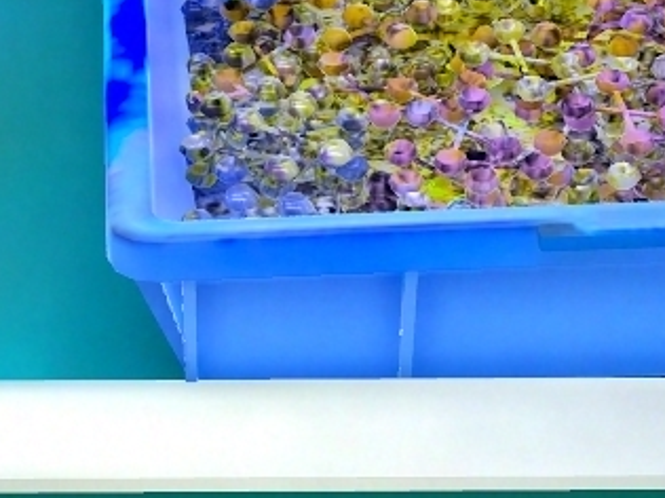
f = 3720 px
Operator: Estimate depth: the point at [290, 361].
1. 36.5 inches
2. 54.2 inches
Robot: 1
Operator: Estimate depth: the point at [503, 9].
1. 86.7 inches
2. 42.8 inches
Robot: 2
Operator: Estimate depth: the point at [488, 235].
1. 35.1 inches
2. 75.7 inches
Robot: 1
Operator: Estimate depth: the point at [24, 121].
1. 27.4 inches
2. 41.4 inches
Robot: 2
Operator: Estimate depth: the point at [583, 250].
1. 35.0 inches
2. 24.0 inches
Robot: 1
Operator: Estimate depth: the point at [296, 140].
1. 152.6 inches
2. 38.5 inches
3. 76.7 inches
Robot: 2
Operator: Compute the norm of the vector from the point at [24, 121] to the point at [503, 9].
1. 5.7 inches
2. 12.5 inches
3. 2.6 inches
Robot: 1
